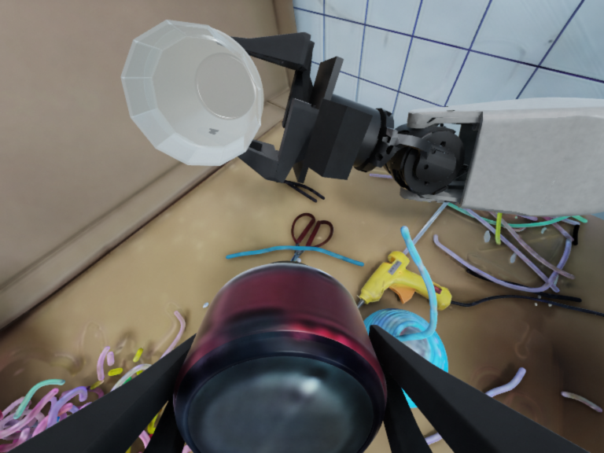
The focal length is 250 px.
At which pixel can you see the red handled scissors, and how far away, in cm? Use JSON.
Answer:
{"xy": [302, 234], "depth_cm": 44.8}

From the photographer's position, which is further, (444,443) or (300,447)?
(444,443)

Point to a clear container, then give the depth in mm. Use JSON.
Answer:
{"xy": [208, 84], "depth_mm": 144}

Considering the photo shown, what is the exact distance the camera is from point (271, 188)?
20.65 inches

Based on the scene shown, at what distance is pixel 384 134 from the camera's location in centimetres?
22.2

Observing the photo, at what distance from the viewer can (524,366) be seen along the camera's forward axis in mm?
331

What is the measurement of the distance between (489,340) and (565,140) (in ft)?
0.926

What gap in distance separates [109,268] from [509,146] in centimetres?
59.2

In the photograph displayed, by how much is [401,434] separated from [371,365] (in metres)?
0.027

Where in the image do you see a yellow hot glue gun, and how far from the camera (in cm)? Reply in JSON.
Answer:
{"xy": [394, 274], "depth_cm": 38.3}

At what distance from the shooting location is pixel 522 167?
0.211 metres

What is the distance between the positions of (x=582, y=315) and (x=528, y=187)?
0.298m

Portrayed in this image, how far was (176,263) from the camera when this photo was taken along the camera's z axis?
17.63 inches

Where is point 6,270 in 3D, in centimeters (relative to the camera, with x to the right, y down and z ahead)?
(-50.4, 7.5, 42.6)

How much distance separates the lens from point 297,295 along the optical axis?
8.2 centimetres

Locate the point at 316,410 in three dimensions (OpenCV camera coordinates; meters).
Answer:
(0.004, 0.055, 0.074)

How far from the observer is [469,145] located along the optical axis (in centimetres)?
27.8

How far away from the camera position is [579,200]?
8.23 inches

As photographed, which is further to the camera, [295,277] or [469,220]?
[469,220]
